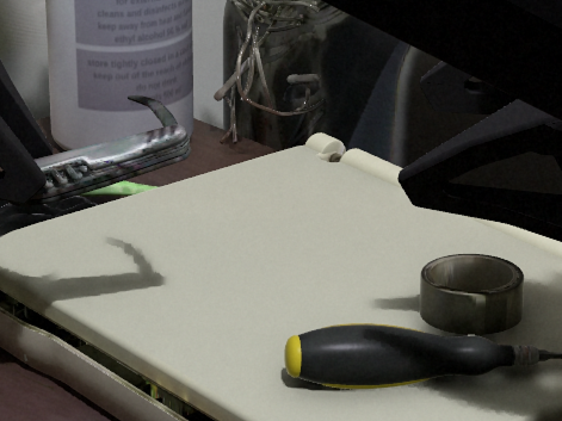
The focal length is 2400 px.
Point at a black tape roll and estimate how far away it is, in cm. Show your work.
Position in the image: (493, 288)
Edge pixels: (420, 294), (523, 294)
Size in pixels = 523 − 420 = 103 px
Physical size ≈ 3.9 cm
Distance from the camera = focal length × physical size / size in pixels = 2400 × 3.9 / 103 = 90.9 cm
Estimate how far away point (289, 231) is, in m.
1.013
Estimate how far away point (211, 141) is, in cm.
121.5
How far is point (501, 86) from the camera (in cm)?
41.1
